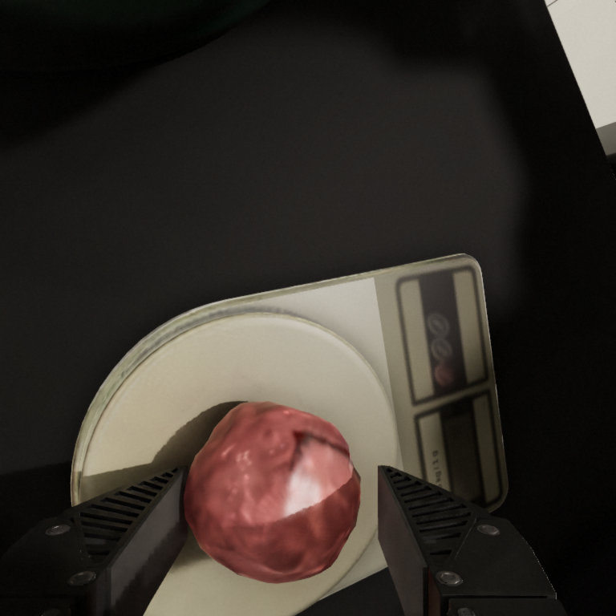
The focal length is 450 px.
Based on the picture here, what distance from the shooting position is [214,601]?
0.614 feet

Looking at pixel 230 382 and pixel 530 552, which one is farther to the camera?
pixel 230 382

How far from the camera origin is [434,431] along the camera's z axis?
0.793ft

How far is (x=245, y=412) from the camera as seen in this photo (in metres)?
0.167

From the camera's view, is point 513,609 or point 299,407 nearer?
point 513,609

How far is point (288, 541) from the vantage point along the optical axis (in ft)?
0.462

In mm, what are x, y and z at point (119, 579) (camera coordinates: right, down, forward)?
(-45, 64, 106)

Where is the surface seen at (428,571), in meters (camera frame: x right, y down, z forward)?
(0.027, 0.060, 0.101)

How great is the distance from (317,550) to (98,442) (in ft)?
0.294

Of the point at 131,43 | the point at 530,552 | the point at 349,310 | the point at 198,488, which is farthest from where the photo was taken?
the point at 349,310

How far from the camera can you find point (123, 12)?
0.144 meters

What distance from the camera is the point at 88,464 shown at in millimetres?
167

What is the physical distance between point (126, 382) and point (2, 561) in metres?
0.074

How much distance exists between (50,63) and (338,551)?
0.690 feet

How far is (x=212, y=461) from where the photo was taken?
6.02 inches

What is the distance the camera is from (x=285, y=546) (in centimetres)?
14.1

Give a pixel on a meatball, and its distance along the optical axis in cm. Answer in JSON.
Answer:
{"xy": [259, 460], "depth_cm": 14.9}
